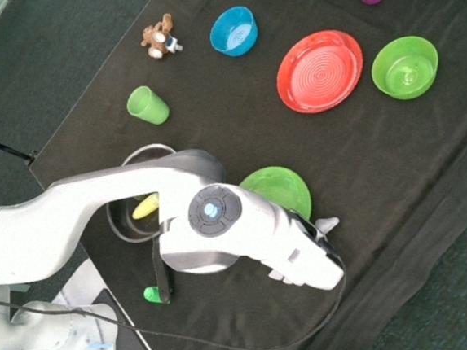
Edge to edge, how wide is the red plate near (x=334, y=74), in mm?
Looks like 188 millimetres.
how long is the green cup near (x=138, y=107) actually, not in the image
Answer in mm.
100 millimetres end to end.
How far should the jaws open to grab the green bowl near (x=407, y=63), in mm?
Close to 113 millimetres.
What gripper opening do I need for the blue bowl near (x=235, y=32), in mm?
Around 115 millimetres across.
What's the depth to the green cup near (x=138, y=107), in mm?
Depth: 1183 millimetres.
